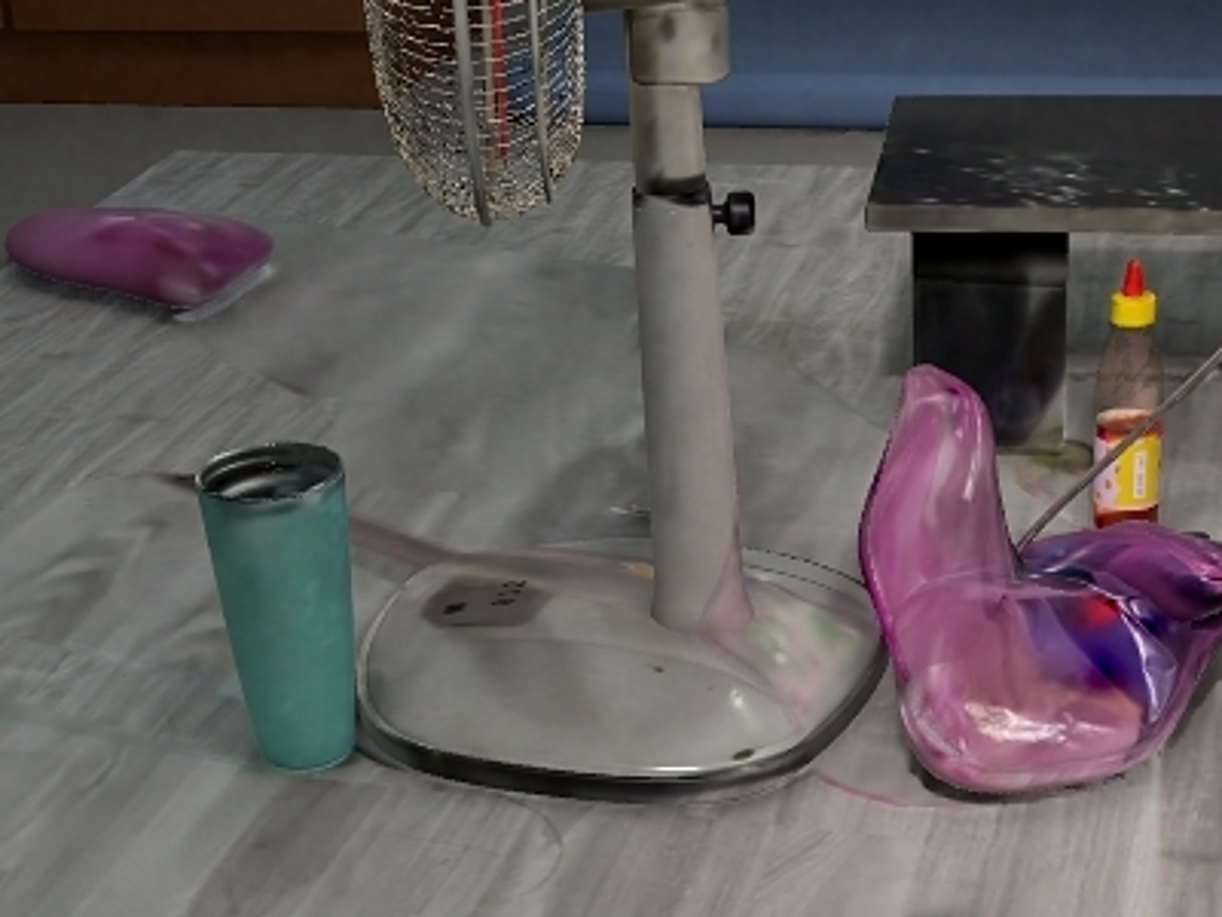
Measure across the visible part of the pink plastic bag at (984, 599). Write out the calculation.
True span ≈ 23.4 cm
Endpoints: (858, 524), (1178, 716)
Span in pixels = sqrt((1178 - 858)^2 + (716 - 524)^2) = 373 px
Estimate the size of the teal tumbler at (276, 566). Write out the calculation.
True span ≈ 20.9 cm
Endpoints: (267, 443), (292, 770)
Span in pixels = sqrt((292 - 267)^2 + (770 - 443)^2) = 328 px
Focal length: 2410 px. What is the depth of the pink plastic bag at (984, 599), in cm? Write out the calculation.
Depth = focal length * true span / span in pixels = 2410 * 23.4 / 373 = 151.2 cm
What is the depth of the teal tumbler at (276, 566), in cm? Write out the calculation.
Depth = focal length * true span / span in pixels = 2410 * 20.9 / 328 = 153.6 cm
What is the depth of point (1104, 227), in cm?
176.7
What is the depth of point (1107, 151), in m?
1.884
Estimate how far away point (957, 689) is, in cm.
142.1
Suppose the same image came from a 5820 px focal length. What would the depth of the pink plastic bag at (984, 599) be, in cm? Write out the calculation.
Depth = focal length * true span / span in pixels = 5820 * 23.4 / 373 = 365.1 cm
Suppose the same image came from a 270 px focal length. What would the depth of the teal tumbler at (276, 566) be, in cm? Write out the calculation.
Depth = focal length * true span / span in pixels = 270 * 20.9 / 328 = 17.2 cm
